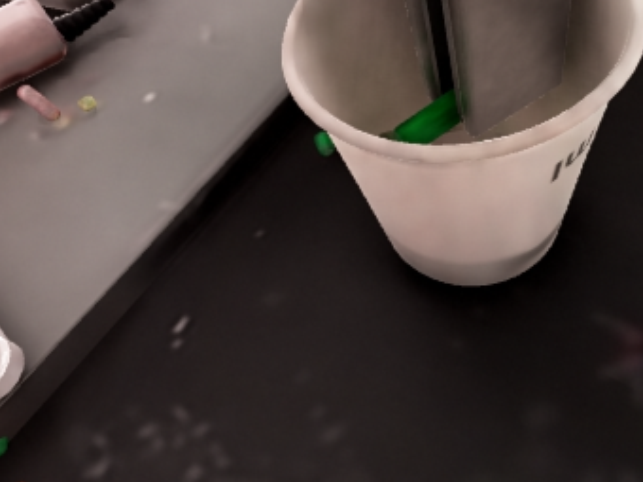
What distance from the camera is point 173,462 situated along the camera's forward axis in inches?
6.10

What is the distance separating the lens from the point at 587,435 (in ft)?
0.431

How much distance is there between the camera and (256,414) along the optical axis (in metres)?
0.155

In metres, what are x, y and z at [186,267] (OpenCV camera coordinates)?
(-0.040, 0.006, 0.183)

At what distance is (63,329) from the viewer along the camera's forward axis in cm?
16.8

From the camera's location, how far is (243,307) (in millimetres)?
171

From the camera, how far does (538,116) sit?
153mm

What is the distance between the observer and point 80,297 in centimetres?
17.2

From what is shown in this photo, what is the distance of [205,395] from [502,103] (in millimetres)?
106

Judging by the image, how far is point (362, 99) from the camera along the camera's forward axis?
0.486ft

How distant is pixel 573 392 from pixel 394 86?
0.089 m

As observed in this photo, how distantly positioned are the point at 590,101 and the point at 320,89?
59mm

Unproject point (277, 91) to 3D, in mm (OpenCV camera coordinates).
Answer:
(-14, -52, 193)

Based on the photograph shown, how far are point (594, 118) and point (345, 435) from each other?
93mm

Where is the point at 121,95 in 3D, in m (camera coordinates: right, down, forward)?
(-0.071, -0.055, 0.212)

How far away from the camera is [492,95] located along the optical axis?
0.384ft
